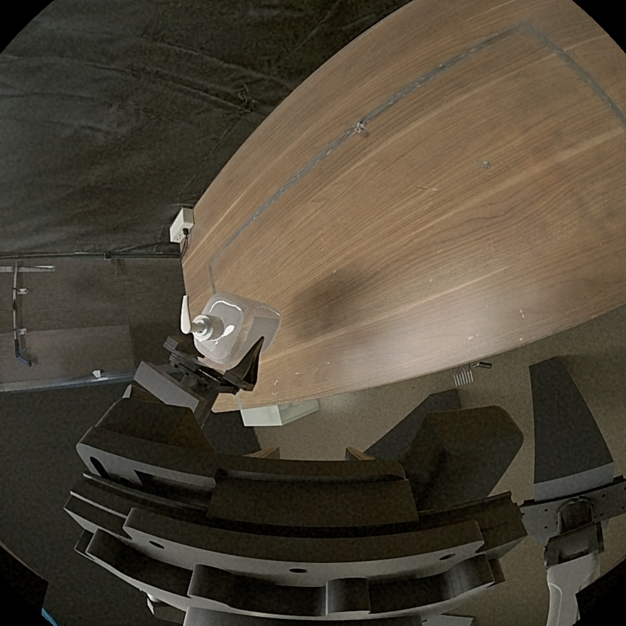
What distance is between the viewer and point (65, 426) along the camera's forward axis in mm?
1178

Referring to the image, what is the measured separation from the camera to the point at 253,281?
691mm

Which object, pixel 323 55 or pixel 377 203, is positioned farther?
pixel 323 55

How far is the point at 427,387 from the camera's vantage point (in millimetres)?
1256

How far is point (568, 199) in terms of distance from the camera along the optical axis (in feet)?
0.805

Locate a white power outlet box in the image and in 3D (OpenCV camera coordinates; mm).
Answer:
[187,214], at (-457, -359, 912)

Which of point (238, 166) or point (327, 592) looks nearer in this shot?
point (327, 592)

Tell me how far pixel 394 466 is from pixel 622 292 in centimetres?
42.9

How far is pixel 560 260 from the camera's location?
0.873 ft

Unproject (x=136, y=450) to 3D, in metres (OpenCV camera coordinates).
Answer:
(-0.029, 0.023, 0.036)

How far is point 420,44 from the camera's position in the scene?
1.121ft

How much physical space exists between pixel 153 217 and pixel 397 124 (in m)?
0.865

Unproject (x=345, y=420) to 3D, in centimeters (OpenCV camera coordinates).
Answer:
(19.7, 64.5, 159.4)

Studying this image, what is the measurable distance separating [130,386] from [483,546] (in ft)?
1.296

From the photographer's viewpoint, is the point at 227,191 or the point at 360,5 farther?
the point at 227,191

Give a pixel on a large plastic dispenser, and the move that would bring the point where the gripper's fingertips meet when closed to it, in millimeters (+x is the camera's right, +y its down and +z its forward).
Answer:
[258, 320], offset (-75, -70, 240)

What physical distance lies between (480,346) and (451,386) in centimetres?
96.4

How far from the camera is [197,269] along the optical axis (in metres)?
0.911

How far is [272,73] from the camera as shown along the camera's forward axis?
0.510 m
